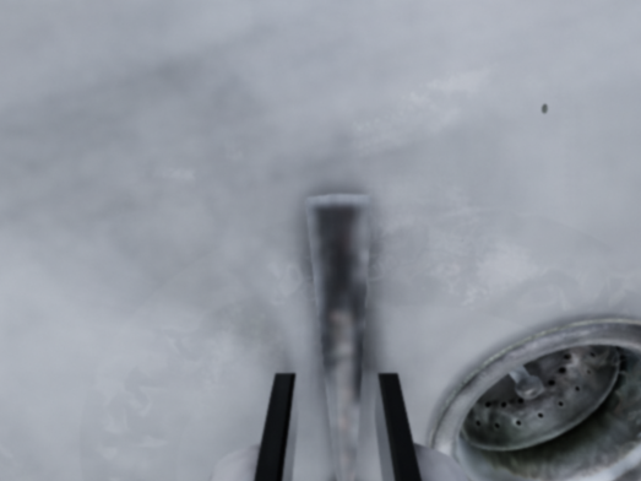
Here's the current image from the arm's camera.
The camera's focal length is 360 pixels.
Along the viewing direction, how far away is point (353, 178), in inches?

Relative to the camera, point (353, 178) sits at a depth of 4.2 inches.

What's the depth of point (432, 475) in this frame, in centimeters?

Point (432, 475) sits 9.0 centimeters from the camera.

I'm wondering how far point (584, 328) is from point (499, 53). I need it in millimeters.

Measured point to point, point (499, 53) and point (584, 328) are 100 millimeters apart.

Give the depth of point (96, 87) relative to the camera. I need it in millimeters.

Point (96, 87) has a depth from the camera of 80 millimeters.

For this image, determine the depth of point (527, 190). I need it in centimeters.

Seen from the camera, point (527, 190) lies at a depth of 10.7 centimeters.

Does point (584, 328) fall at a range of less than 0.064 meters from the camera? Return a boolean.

False

